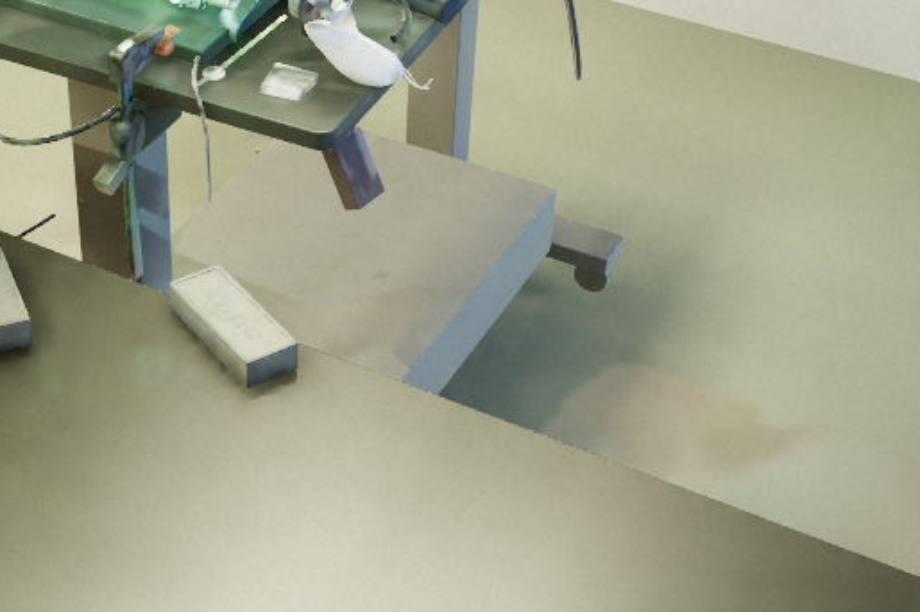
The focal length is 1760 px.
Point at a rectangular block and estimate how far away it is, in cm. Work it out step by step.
Pixel: (224, 331)
Edge pixels: (210, 348), (256, 302)
Apparent span = √((256 - 210)² + (348 - 302)²) = 65 px
True span ≈ 5.5 cm
Distance = focal length · true span / apparent span = 1760 · 5.5 / 65 = 148.9 cm
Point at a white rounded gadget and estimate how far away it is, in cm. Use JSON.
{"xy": [319, 17], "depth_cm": 157.3}
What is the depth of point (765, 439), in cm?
245.2
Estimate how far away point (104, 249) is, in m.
1.888
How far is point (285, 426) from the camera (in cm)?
137.2
